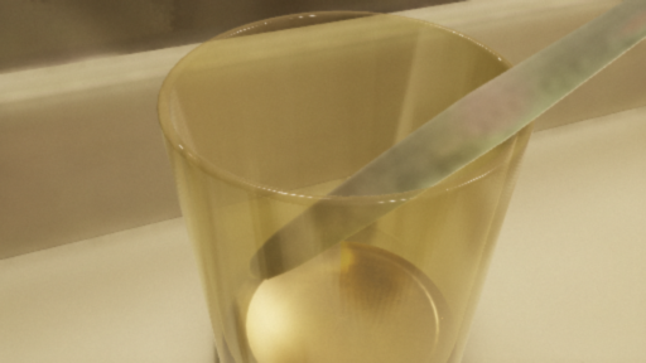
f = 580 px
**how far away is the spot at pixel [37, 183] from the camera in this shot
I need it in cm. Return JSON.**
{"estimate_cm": 18.6}

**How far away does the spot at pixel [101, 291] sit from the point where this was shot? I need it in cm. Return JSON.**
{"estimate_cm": 18.7}

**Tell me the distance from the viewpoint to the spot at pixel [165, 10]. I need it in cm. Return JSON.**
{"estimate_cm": 18.2}

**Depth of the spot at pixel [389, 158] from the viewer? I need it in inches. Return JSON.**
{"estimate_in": 4.4}

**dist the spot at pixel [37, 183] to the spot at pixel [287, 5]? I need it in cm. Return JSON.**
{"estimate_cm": 10.1}

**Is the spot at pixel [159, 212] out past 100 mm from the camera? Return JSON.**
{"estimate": true}

